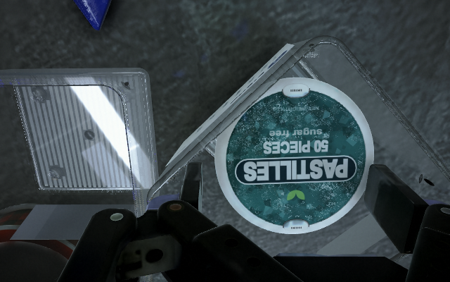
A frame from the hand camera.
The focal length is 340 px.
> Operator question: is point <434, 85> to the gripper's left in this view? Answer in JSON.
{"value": false}
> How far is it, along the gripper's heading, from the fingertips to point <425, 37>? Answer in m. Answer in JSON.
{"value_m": 0.04}
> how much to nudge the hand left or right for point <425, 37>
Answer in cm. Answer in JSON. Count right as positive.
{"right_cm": 8}
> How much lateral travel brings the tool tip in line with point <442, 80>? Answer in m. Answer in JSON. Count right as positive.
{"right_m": 0.10}
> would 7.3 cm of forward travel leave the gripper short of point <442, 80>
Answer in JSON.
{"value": false}
